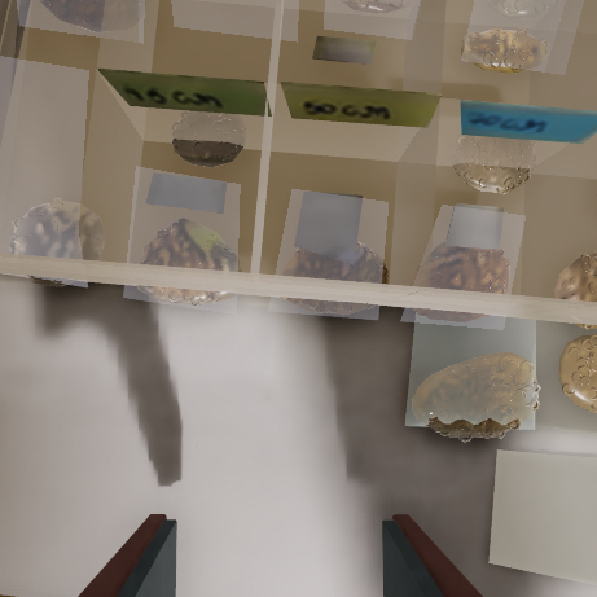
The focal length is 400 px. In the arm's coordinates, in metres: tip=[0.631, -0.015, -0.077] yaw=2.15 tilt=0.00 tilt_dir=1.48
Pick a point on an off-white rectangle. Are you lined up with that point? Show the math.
Off-white rectangle: pixel (592, 526)
Spot straight below the gripper: (278, 513)
Offset right in the picture ≈ 0.097 m
Offset up in the picture ≈ -0.003 m
Picture right, in the arm's axes = (cos(yaw), sin(yaw)) = (cos(2.15), sin(2.15)) = (-0.547, 0.837)
Picture up, in the arm's axes = (-sin(yaw), cos(yaw)) = (-0.837, -0.547)
Move = offset right × picture right + offset up × picture up = 0.097 × (-0.547, 0.837) + (-0.003) × (-0.837, -0.547) = (-0.051, 0.083) m
Target = tip + move = (0.631, -0.015) + (-0.051, 0.083) = (0.580, 0.068) m
Length of the move = √((-0.051)² + 0.083²) = 0.097 m
Lined up (within 0.02 m)? 0.097 ≥ 0.02, so no
